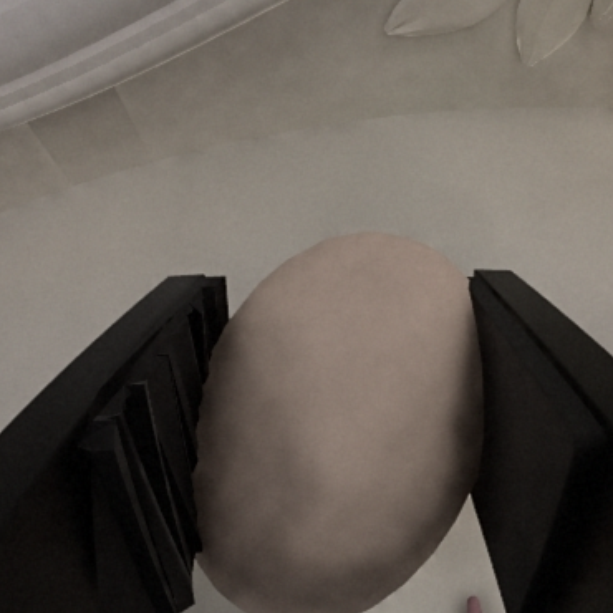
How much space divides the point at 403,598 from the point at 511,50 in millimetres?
228

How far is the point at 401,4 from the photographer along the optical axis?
0.142 meters

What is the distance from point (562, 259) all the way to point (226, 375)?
0.127 meters

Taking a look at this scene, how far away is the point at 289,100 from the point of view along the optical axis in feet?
0.584

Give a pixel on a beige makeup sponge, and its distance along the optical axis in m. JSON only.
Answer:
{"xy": [371, 403], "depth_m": 0.054}

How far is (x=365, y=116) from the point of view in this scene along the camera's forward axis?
18.8 centimetres

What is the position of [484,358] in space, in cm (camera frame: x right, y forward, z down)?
(2.3, 6.0, 0.6)

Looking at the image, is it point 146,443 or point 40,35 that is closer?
point 146,443

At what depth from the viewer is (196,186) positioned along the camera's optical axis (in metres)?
0.184

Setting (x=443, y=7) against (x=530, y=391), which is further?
(x=443, y=7)

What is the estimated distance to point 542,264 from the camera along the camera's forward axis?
14.5 centimetres

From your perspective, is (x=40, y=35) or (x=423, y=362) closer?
(x=423, y=362)

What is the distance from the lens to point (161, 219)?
17.9 cm

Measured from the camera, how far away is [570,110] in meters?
0.180

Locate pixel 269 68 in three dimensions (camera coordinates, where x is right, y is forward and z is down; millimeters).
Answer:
(-14, 165, -87)

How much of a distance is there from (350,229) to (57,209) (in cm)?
12.9

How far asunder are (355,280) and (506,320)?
0.020 metres

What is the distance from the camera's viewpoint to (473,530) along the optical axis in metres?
0.190
